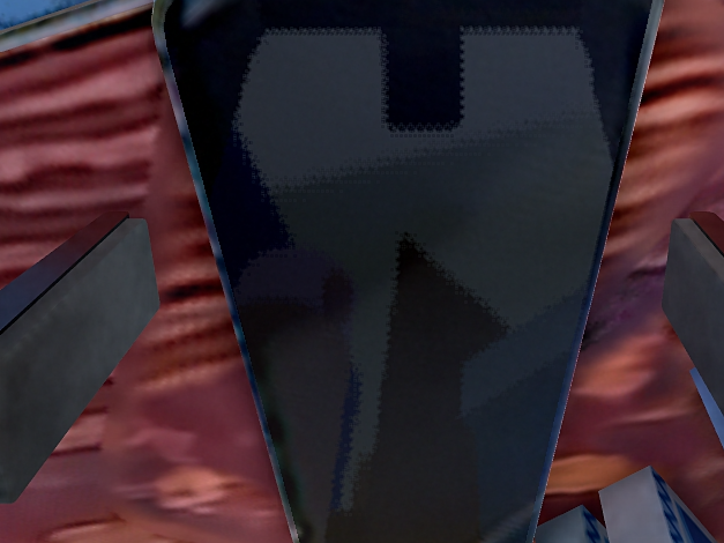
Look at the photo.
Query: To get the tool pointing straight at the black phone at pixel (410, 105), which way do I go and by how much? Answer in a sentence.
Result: To line the gripper up with the black phone, it should move 0.0 inches right and 1.0 inches up.
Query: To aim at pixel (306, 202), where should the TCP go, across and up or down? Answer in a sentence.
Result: The lateral and vertical move bringing the gripper in line with pixel (306, 202) is 0.8 inches left and 0.3 inches up.
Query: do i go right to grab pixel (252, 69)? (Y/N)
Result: N.
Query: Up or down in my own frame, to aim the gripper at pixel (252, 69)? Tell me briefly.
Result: Move up.
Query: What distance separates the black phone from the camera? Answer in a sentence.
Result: The camera is separated from the black phone by 4.9 inches.
